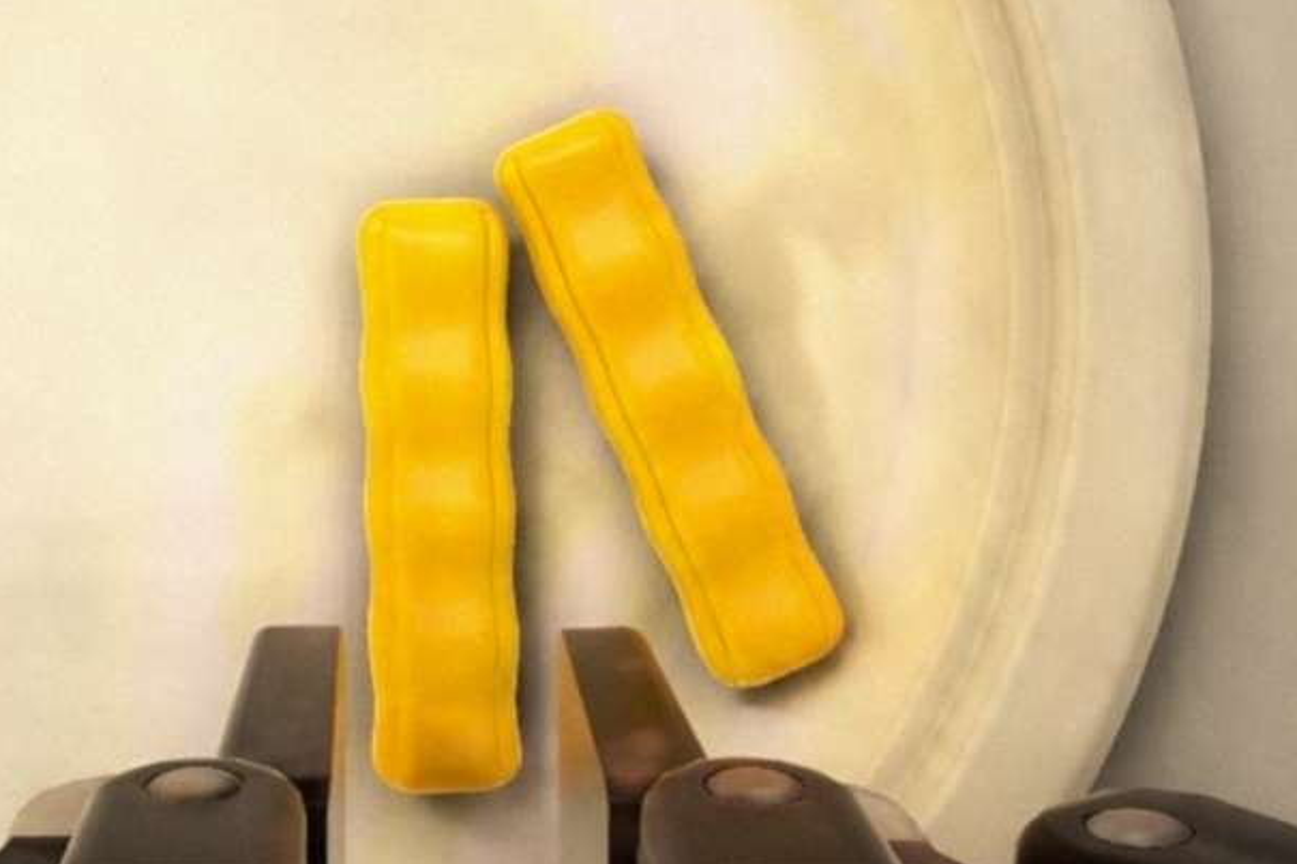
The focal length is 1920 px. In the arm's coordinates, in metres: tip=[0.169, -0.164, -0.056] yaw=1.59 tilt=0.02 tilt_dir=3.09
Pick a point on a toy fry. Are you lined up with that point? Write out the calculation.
Toy fry: pixel (444, 614)
Spot straight below the gripper: (440, 683)
Error right in the image ≈ 0.000 m
Error up in the image ≈ 0.006 m
Image right, in the arm's axes = (cos(yaw), sin(yaw)) = (cos(1.59), sin(1.59)) = (-0.019, 1.000)
Image up, in the arm's axes = (-sin(yaw), cos(yaw)) = (-1.000, -0.019)
Move = error right × image right + error up × image up = 0.000 × (-0.019, 1.000) + 0.006 × (-1.000, -0.019) = (-0.006, 0.000) m
New position = tip + move = (0.169, -0.164) + (-0.006, 0.000) = (0.163, -0.164) m
Length of the move = √((-0.006)² + 0.000²) = 0.006 m
Lined up (within 0.02 m)? 0.006 < 0.02, so yes
